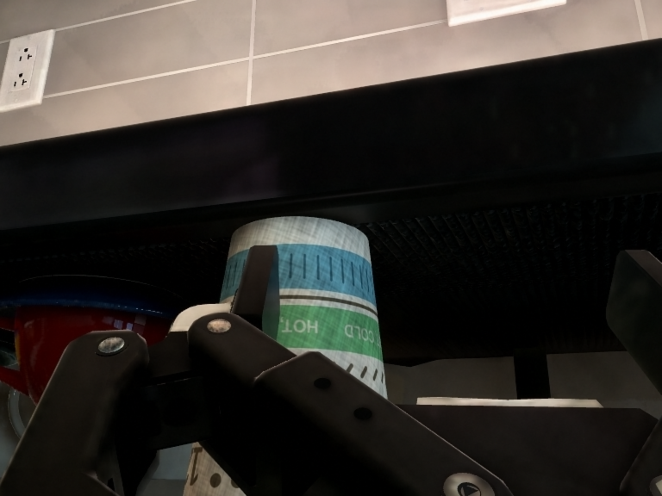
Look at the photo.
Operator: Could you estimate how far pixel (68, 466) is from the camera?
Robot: about 8.3 centimetres
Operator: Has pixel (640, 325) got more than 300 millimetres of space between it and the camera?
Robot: no
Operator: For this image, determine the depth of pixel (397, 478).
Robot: about 7.6 centimetres
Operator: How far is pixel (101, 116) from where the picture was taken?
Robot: about 75.1 centimetres
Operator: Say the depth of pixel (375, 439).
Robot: about 8.2 centimetres
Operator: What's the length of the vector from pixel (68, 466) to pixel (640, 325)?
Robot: about 12.5 centimetres
